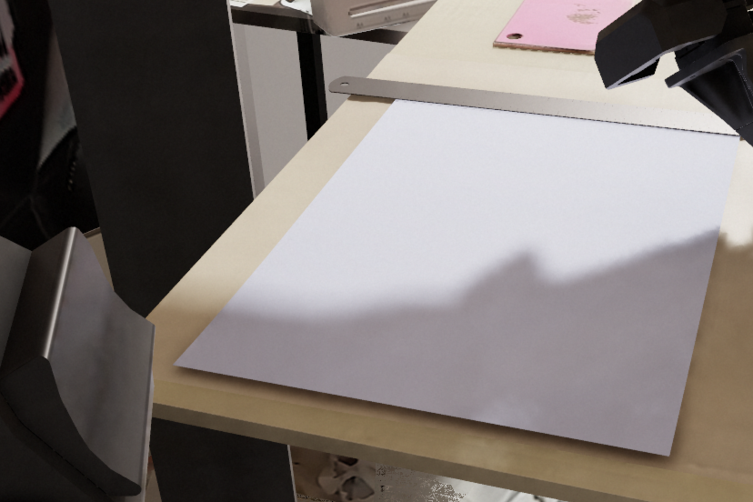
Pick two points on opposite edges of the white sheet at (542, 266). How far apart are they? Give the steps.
Actual size: about 21.4 cm
Opposite edges: (295, 221), (704, 296)
Apparent size = sqrt((704 - 295)^2 + (296 - 221)^2) = 416 px
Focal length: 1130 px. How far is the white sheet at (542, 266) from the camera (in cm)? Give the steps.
Depth = focal length * actual size / apparent size = 1130 * 21.4 / 416 = 58.1 cm
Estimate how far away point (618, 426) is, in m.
0.453
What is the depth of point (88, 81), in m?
0.954
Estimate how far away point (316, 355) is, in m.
0.497
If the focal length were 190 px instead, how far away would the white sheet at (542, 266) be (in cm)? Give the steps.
Depth = focal length * actual size / apparent size = 190 * 21.4 / 416 = 9.8 cm
